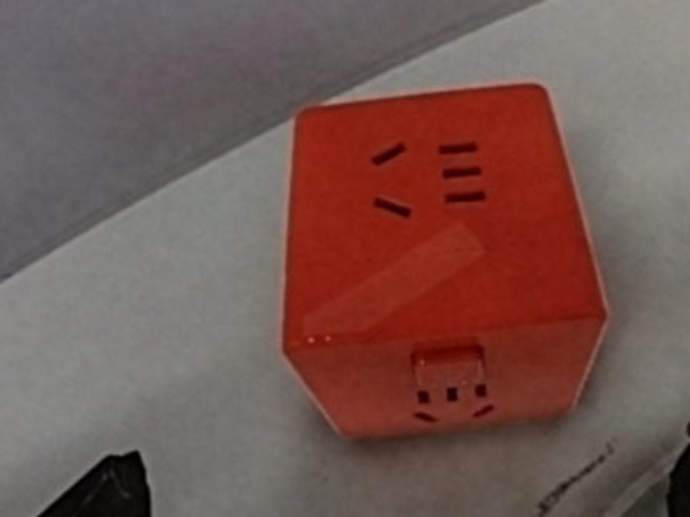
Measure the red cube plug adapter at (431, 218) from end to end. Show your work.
Actual size ≈ 7.9 cm
Endpoints: (418, 92), (455, 428)
Size in pixels = sqrt((455 - 418)^2 + (428 - 92)^2) = 338 px
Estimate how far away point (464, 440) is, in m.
0.154
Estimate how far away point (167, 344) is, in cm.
17.5
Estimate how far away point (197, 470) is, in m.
0.153
